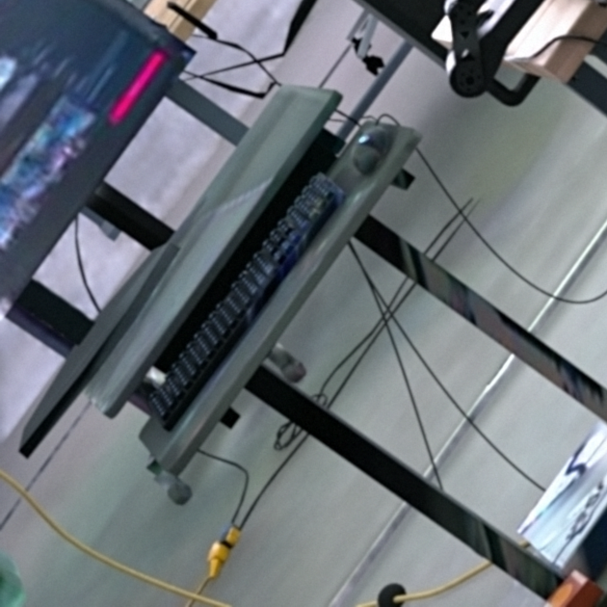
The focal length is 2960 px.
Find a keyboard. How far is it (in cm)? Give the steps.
Position in the image: (189, 382)
Opposite edges: (157, 418), (332, 182)
Apparent size = √((332 - 157)² + (418 - 182)²) = 294 px
True size ≈ 43.8 cm
Distance from the camera = focal length · true size / apparent size = 2960 · 43.8 / 294 = 441.0 cm
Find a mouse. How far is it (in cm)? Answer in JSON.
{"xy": [377, 138], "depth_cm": 434.1}
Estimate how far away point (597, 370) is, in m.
5.87
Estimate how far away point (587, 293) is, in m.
6.23
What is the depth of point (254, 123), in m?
4.96
